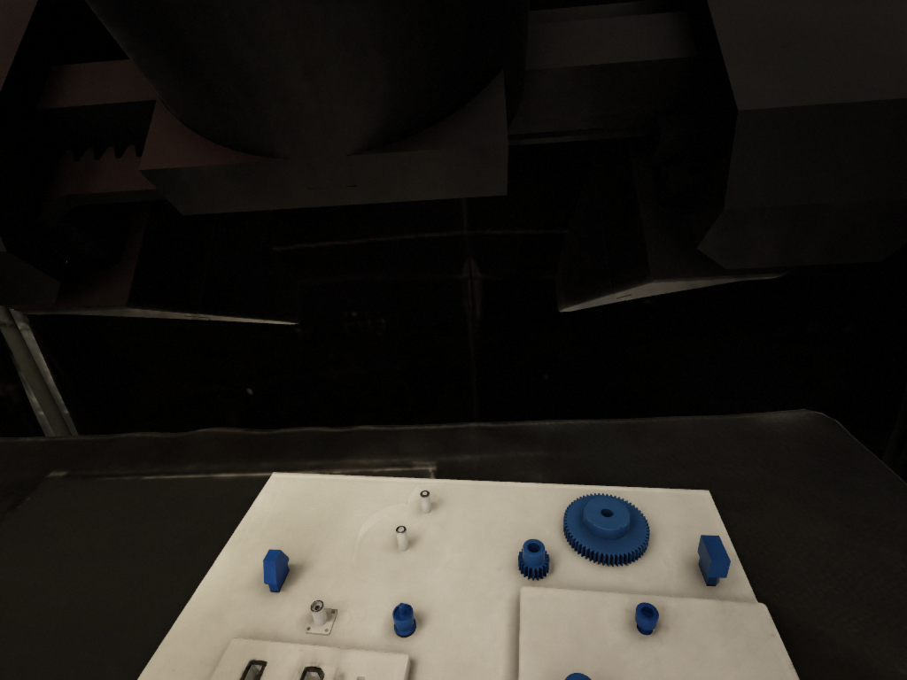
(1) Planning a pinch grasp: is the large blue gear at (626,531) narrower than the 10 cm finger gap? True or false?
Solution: True
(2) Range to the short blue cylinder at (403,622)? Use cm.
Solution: 31.6
